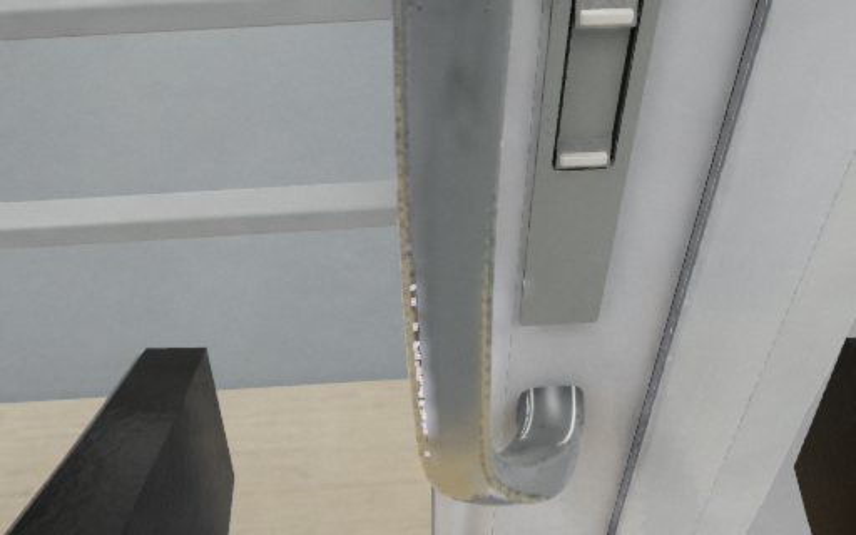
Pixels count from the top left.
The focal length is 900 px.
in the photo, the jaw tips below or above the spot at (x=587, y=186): Below
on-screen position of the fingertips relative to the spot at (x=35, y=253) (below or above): Below
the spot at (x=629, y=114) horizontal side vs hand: Right
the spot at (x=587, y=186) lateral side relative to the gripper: Right
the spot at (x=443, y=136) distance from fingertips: 3 inches
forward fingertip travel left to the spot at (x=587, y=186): 6 inches
